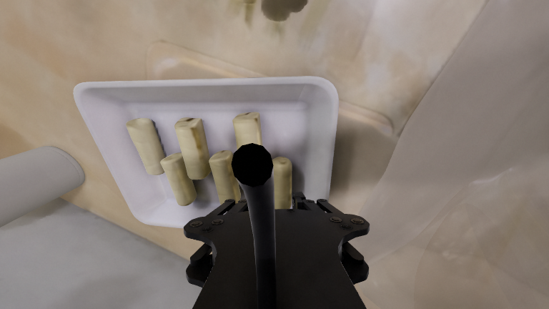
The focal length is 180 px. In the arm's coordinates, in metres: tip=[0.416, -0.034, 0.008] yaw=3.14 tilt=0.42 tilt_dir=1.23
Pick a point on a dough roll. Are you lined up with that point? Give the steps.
Dough roll: at (187, 192)
Going straight down, the gripper lands at: (278, 185)
Error right in the picture ≈ -0.110 m
Error up in the picture ≈ -0.025 m
Picture right, in the arm's axes = (cos(yaw), sin(yaw)) = (cos(3.14), sin(3.14)) = (-1.000, 0.002)
Picture up, in the arm's axes = (-sin(yaw), cos(yaw)) = (-0.002, -1.000)
Move = error right × picture right + error up × picture up = -0.110 × (-1.000, 0.002) + (-0.025) × (-0.002, -1.000) = (0.110, 0.025) m
New position = tip + move = (0.416, -0.034) + (0.110, 0.025) = (0.526, -0.009) m
Length of the move = √(0.110² + 0.025²) = 0.113 m
Lined up (within 0.02 m)? 0.113 ≥ 0.02, so no
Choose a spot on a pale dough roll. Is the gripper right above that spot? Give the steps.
Pale dough roll: at (150, 155)
Going straight down, the gripper lands at: (278, 185)
Error right in the picture ≈ -0.144 m
Error up in the picture ≈ 0.021 m
Picture right, in the arm's axes = (cos(yaw), sin(yaw)) = (cos(3.14), sin(3.14)) = (-1.000, 0.002)
Picture up, in the arm's axes = (-sin(yaw), cos(yaw)) = (-0.002, -1.000)
Move = error right × picture right + error up × picture up = -0.144 × (-1.000, 0.002) + 0.021 × (-0.002, -1.000) = (0.144, -0.021) m
New position = tip + move = (0.416, -0.034) + (0.144, -0.021) = (0.560, -0.055) m
Length of the move = √(0.144² + (-0.021)²) = 0.146 m
Lined up (within 0.02 m)? 0.146 ≥ 0.02, so no
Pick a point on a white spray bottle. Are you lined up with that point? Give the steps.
White spray bottle: at (46, 175)
Going straight down, the gripper lands at: (278, 185)
Error right in the picture ≈ -0.284 m
Error up in the picture ≈ -0.009 m, after correcting for the viewing angle (in raw pixels, the point is above the landing spot)
Picture right, in the arm's axes = (cos(yaw), sin(yaw)) = (cos(3.14), sin(3.14)) = (-1.000, 0.002)
Picture up, in the arm's axes = (-sin(yaw), cos(yaw)) = (-0.002, -1.000)
Move = error right × picture right + error up × picture up = -0.284 × (-1.000, 0.002) + (-0.009) × (-0.002, -1.000) = (0.284, 0.008) m
New position = tip + move = (0.416, -0.034) + (0.284, 0.008) = (0.700, -0.026) m
Length of the move = √(0.284² + 0.008²) = 0.284 m
Lined up (within 0.02 m)? 0.284 ≥ 0.02, so no
